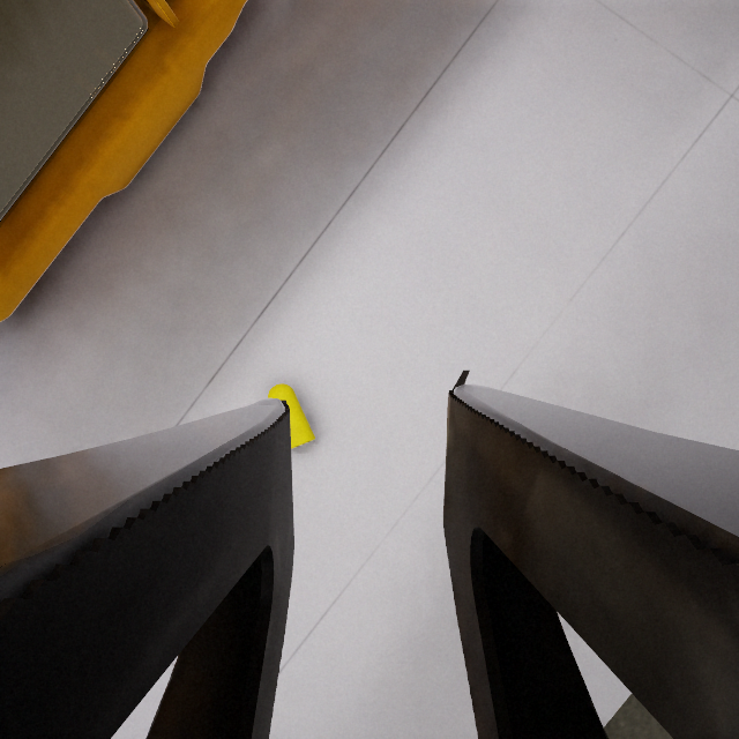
the point at (640,704) or the point at (685,95) nearer camera:
point at (685,95)
the point at (647,689) camera range (cm):
2
the point at (647,689) to the point at (285,576) dist (cm):
4
